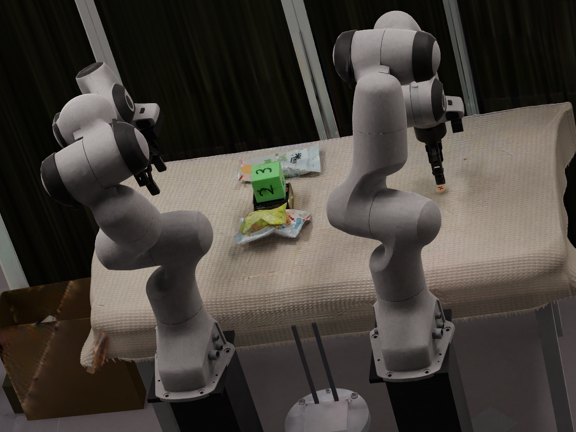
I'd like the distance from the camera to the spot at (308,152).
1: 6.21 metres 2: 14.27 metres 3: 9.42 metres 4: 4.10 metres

4

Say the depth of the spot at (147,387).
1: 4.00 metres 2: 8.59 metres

1

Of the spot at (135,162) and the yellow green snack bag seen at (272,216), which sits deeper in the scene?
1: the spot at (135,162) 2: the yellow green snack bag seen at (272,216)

2

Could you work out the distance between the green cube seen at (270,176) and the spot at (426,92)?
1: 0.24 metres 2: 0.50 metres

2

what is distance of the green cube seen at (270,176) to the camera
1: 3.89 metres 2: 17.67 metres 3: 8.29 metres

1

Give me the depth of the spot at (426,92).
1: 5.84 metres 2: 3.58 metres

2

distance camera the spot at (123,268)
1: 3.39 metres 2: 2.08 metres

1

